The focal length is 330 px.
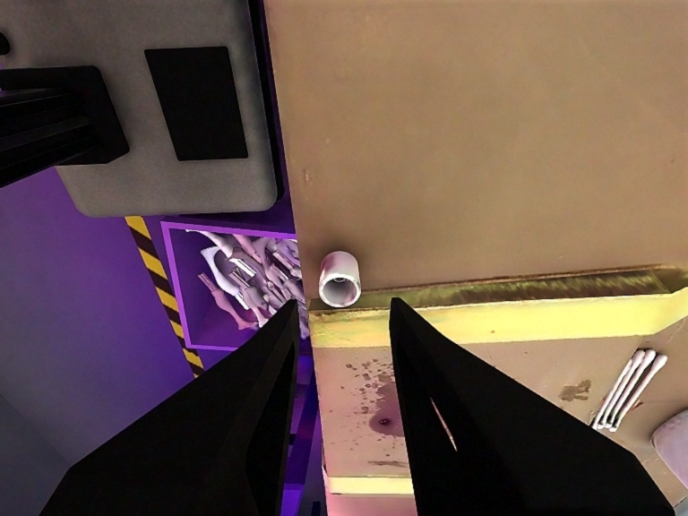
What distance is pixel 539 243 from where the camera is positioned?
0.137 metres

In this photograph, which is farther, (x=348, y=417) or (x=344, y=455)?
(x=344, y=455)

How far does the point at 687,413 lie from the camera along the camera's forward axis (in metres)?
0.202

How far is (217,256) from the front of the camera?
1.021m

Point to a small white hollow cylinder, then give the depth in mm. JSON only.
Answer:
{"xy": [335, 266], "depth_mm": 127}

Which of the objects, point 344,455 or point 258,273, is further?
point 258,273

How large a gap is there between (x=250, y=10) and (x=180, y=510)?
79.5 cm

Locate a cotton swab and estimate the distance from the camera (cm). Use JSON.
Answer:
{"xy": [609, 420], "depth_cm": 20.5}

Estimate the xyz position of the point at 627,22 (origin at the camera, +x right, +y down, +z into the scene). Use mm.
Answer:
(84, -70, 97)

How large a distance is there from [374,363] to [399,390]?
0.061m

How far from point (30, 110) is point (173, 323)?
0.903 m

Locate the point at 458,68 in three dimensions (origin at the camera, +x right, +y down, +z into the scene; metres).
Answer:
(0.036, -0.059, 0.102)

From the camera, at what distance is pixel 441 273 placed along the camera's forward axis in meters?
0.145

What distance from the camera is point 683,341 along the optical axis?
6.77 inches

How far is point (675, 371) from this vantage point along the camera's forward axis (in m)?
0.185

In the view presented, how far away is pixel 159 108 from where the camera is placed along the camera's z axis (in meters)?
0.639

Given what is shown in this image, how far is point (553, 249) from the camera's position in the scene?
13.9 cm

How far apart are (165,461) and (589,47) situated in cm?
14.6

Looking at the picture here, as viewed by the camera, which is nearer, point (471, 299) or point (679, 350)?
point (471, 299)
